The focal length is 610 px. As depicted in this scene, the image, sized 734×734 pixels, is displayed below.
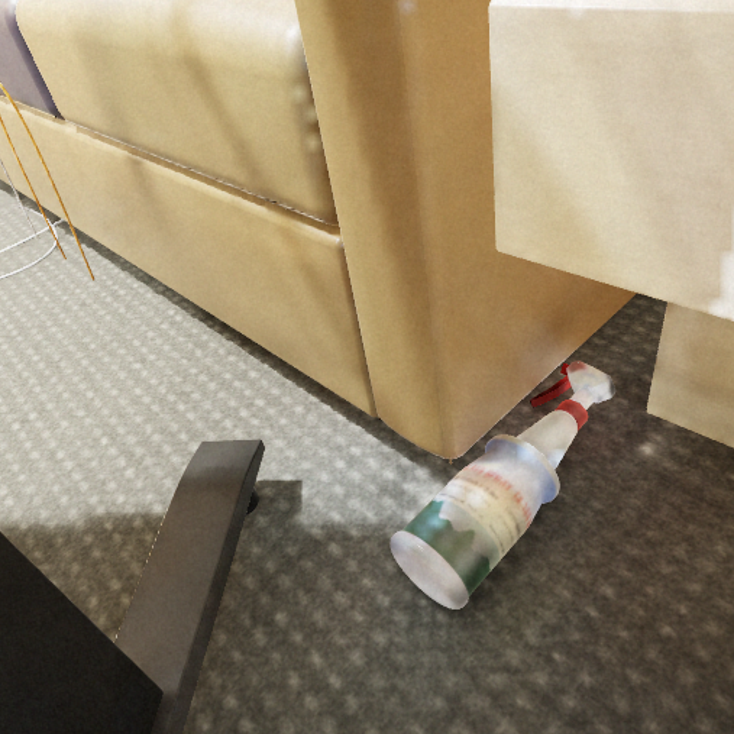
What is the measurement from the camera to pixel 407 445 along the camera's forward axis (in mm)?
709

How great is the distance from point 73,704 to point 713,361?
52.1 centimetres

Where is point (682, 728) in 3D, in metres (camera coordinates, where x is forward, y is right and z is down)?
(0.453, 0.238, 0.273)

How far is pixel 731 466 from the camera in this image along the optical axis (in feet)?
2.014

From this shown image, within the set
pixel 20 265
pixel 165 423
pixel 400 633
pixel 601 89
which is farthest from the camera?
pixel 20 265

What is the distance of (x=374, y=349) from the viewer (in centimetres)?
55.3

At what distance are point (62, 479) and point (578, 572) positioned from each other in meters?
0.609

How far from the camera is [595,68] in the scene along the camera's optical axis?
197 mm

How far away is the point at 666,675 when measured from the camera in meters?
0.482

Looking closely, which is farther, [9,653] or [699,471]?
[699,471]

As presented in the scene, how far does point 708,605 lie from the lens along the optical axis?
51.7 cm

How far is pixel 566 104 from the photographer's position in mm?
210

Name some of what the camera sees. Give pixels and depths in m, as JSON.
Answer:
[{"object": "spray bottle", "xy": [524, 465], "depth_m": 0.571}]

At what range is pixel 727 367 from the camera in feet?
1.619

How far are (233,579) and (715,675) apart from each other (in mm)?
434

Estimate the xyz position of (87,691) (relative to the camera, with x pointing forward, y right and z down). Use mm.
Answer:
(377, -173, 201)

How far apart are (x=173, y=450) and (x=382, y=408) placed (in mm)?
311

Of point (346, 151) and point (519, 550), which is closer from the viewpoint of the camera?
point (346, 151)
